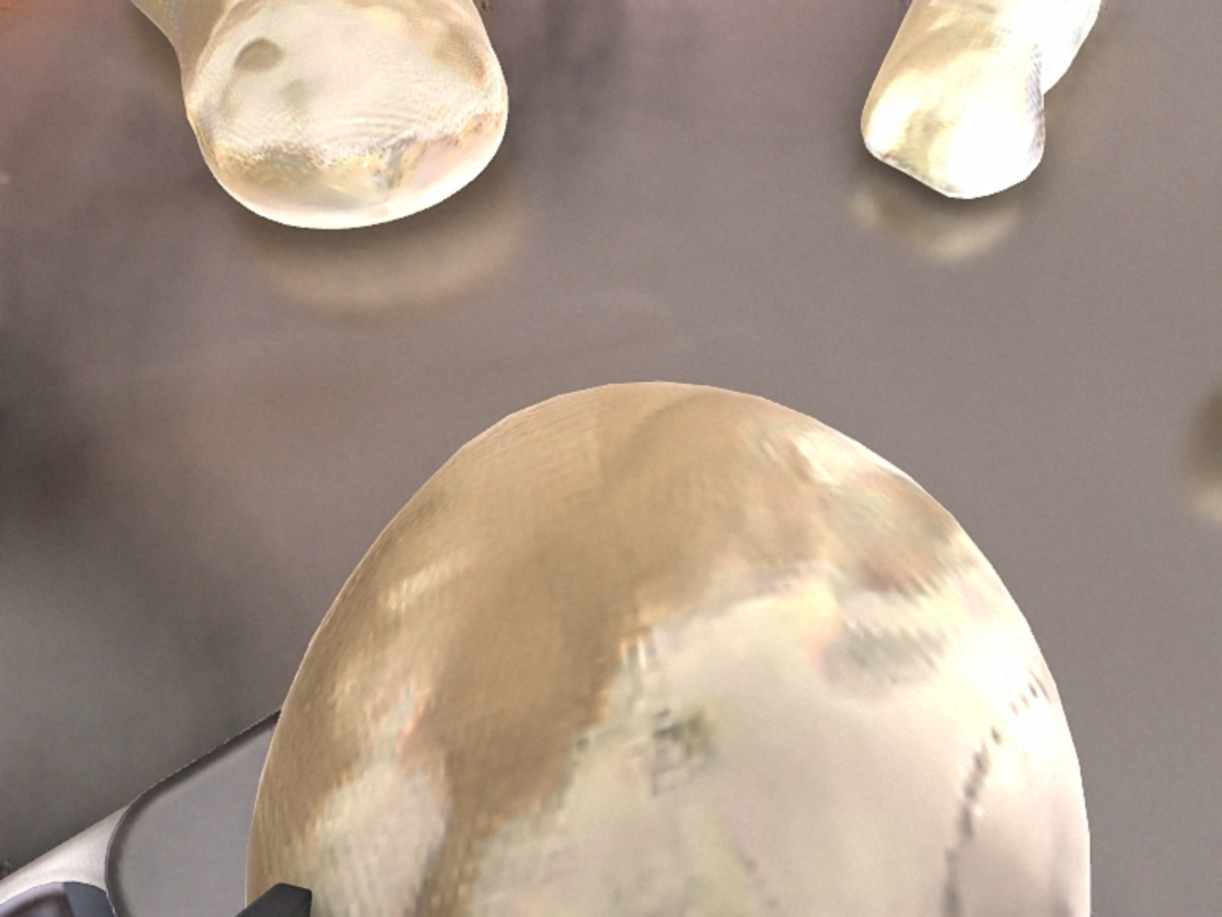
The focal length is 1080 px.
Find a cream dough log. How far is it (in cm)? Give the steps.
Pixel: (984, 104)
Endpoints: (891, 46), (1043, 106)
Size in pixels = √((1043 - 891)² + (106 - 46)²) = 163 px
Actual size ≈ 4.3 cm
Depth = focal length · actual size / size in pixels = 1080 · 4.3 / 163 = 28.5 cm
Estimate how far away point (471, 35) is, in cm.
27.5
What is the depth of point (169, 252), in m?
0.281
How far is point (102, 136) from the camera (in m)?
0.304
